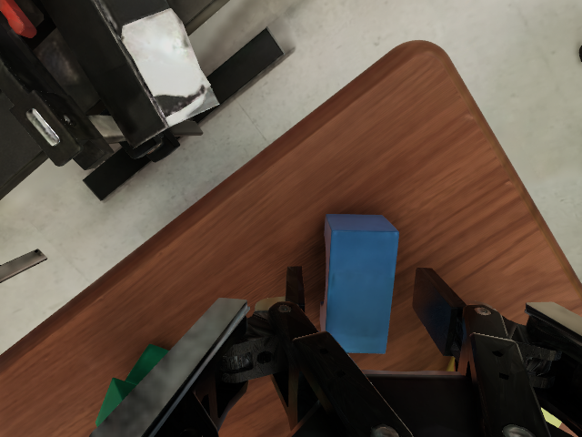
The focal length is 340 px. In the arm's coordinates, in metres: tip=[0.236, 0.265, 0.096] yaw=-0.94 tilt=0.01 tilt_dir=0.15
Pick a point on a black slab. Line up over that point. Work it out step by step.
Black slab: at (145, 55)
Where the gripper would land: (351, 270)
Offset right in the picture ≈ -0.110 m
Offset up in the picture ≈ 0.109 m
Picture right, in the arm's axes = (cos(yaw), sin(yaw)) = (cos(-0.94), sin(-0.94)) = (0.590, -0.808)
Picture up, in the arm's axes = (-sin(yaw), cos(yaw)) = (0.808, 0.590)
Move = offset right × picture right + offset up × picture up = -0.110 × (0.590, -0.808) + 0.109 × (0.808, 0.590) = (0.023, 0.153) m
Target = tip + move = (0.236, 0.265) + (0.023, 0.153) = (0.259, 0.418) m
Length of the move = √(0.023² + 0.153²) = 0.155 m
Already lined up (within 0.02 m)? 0.155 ≥ 0.02, so no
